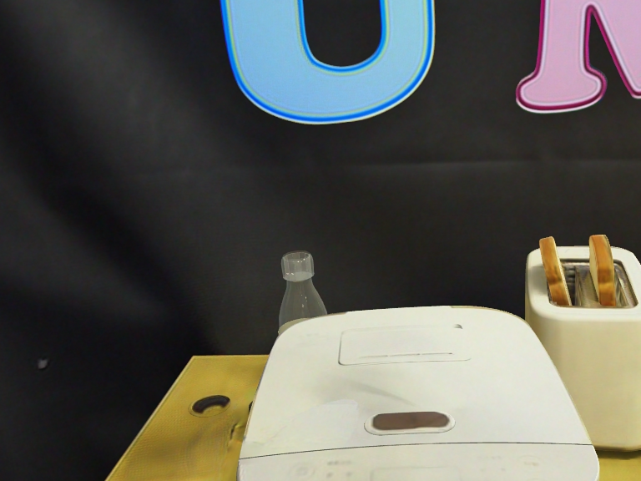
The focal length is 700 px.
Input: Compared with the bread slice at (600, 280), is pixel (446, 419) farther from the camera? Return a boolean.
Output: false
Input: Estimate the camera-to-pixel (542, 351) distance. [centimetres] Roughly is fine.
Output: around 57 centimeters
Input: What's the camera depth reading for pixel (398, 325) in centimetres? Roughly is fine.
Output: around 63 centimeters
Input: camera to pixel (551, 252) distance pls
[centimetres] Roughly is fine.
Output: around 74 centimeters
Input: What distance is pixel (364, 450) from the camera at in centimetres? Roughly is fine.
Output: around 45 centimeters
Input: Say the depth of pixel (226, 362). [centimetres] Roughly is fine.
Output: around 102 centimeters
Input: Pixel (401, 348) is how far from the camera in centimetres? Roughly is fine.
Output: around 58 centimeters
